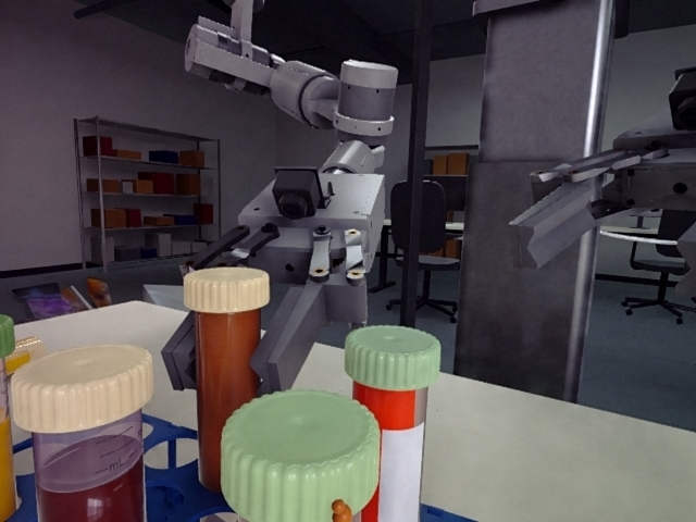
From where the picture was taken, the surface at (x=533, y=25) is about 44 centimeters away.
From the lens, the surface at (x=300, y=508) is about 7 centimeters away.
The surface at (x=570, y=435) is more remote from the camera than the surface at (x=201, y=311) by 15 centimeters.
